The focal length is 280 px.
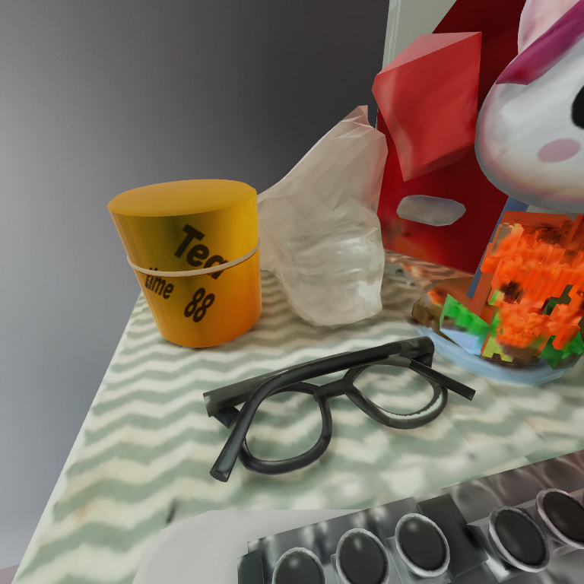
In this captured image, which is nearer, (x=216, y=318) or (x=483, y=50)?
(x=216, y=318)

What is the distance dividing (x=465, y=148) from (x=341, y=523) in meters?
0.180

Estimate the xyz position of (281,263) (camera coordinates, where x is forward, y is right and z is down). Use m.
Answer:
(0.277, -0.010, -0.028)

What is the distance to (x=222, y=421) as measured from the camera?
0.499 ft

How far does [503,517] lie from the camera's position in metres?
0.092

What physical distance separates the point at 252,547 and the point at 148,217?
0.161m

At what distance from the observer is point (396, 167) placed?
315 mm

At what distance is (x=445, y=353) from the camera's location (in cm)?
20.5

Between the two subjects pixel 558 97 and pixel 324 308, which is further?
pixel 324 308

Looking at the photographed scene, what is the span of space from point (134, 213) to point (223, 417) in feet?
0.411

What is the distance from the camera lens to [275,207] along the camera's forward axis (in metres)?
0.295

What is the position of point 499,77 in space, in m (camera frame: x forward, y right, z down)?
(0.122, 0.089, -0.092)

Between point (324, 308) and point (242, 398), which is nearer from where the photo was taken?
point (242, 398)

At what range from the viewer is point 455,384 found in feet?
0.526

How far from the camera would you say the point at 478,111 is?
246mm

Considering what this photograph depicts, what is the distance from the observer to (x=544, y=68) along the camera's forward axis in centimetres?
10.8
